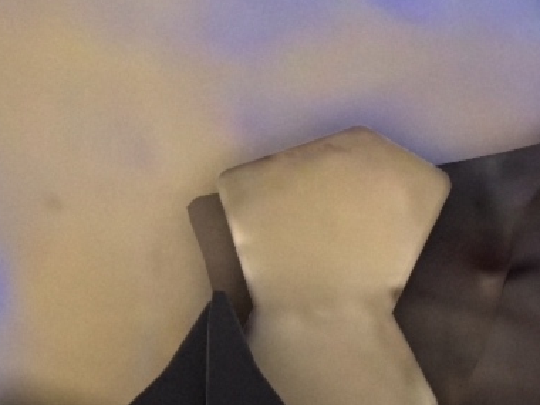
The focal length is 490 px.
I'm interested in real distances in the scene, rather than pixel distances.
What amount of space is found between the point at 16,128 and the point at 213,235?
0.204 ft

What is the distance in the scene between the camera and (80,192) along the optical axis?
5.06 inches

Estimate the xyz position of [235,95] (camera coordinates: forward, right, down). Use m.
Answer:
(0.132, -0.010, -0.029)

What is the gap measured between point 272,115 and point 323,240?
0.037m

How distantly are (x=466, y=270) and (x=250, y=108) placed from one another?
0.068m

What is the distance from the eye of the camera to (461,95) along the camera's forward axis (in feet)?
0.444

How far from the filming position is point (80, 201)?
12.8 centimetres

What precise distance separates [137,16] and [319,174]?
0.067 m

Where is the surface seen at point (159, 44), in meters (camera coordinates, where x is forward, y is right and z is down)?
(0.133, -0.031, -0.044)

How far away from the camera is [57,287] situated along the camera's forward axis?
12.6 cm

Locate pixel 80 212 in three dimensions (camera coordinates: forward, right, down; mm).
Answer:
(128, -51, 3)

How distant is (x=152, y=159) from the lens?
0.130m

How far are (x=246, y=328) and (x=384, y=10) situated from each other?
0.302 ft

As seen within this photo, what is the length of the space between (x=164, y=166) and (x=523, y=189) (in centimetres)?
8.9

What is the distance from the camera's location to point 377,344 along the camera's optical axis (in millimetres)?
116

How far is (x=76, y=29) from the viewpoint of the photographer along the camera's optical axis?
0.433 feet

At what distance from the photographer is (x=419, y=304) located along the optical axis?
0.125 m

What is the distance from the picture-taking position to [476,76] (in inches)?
5.35
